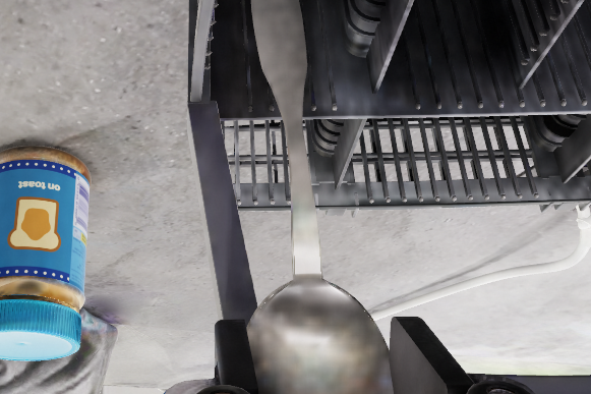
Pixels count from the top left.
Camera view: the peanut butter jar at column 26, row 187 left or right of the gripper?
Left
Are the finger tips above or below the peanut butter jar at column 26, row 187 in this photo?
Below
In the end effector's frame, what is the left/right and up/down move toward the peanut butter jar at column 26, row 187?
Left by 138 mm, then down by 17 mm
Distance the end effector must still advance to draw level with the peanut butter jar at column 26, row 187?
278 mm
